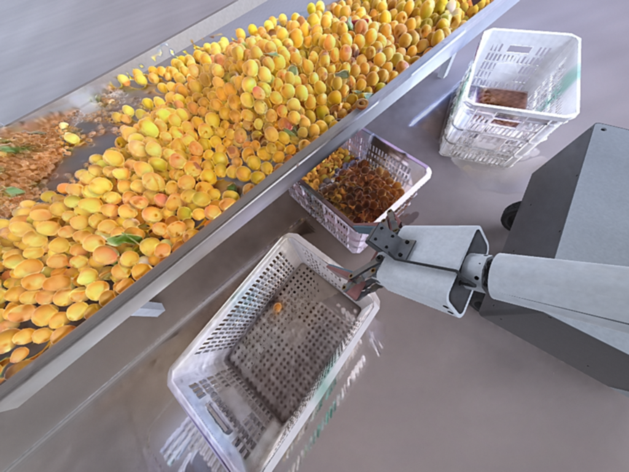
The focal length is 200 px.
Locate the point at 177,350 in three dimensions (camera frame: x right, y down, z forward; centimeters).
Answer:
(-55.1, 45.9, 82.2)

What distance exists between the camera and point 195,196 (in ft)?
1.697

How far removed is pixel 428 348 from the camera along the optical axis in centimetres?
71.6

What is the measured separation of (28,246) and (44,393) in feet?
2.467

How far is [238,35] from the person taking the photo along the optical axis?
91.1 cm

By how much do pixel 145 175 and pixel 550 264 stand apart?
0.711 m

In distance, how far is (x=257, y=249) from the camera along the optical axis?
952mm

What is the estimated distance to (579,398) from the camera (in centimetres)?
61.7

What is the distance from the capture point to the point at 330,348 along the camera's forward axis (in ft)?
2.474

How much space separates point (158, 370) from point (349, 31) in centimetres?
138.6

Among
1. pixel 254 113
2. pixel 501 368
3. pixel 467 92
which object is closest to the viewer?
pixel 254 113

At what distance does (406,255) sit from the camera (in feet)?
0.740

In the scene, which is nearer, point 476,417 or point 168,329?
point 476,417

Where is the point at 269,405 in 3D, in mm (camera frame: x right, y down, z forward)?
(-157, 589, 710)

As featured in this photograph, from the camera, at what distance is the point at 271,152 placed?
58.0 centimetres

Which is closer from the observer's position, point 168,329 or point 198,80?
point 198,80

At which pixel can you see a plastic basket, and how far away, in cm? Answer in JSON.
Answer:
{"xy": [419, 169], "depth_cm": 72.5}

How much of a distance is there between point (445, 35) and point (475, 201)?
629 mm
